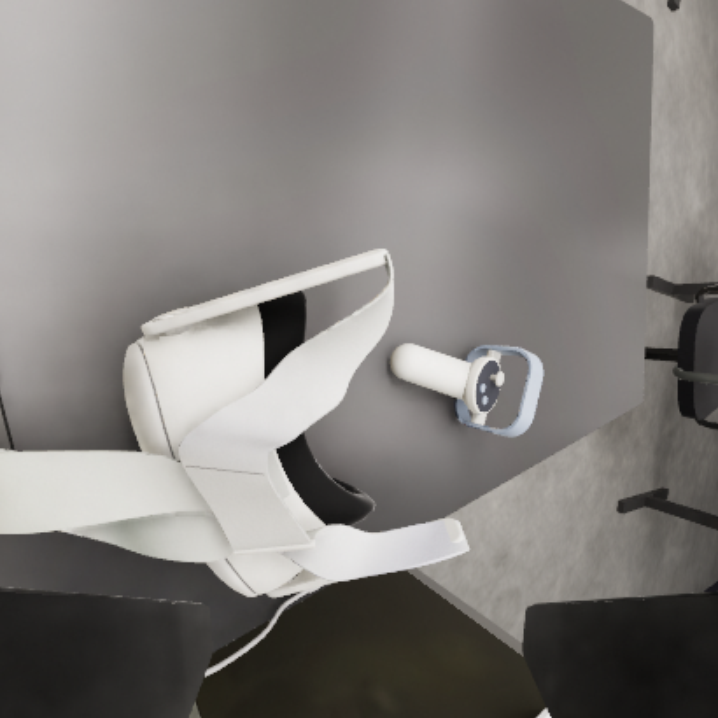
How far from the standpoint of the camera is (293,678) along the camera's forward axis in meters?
0.73

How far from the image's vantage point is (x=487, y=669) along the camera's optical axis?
0.82 meters

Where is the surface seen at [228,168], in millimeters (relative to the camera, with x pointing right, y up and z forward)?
(-89, 130, 292)

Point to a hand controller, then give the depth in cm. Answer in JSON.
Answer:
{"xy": [459, 382], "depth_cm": 39.1}

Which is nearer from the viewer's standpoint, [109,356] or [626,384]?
[109,356]

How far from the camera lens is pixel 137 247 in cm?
26.3

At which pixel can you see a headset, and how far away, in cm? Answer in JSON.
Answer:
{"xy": [198, 412], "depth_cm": 21.4}

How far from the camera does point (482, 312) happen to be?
0.46m

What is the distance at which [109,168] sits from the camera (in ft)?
0.82

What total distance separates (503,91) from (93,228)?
416mm

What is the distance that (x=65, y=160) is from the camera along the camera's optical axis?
239 mm

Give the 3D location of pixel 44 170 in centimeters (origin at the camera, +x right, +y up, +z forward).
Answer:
(-17.4, 10.4, 23.4)

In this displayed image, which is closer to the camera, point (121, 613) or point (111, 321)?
point (121, 613)

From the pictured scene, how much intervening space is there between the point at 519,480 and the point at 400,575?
95.6 cm

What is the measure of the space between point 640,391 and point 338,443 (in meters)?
0.59

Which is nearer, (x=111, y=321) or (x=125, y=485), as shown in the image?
(x=125, y=485)

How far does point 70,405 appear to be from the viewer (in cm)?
25.0

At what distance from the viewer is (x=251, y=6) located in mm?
291

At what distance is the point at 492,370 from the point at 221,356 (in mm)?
274
